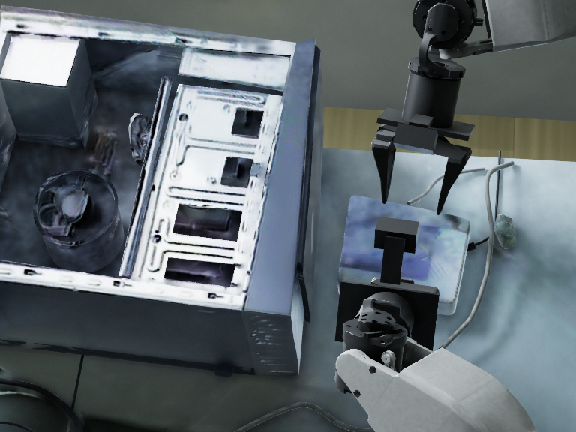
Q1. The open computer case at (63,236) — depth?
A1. 5.3ft

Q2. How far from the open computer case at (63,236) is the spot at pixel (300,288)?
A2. 0.9ft

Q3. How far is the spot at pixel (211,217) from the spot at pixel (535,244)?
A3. 1.3ft

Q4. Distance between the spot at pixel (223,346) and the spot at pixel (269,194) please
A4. 0.6ft

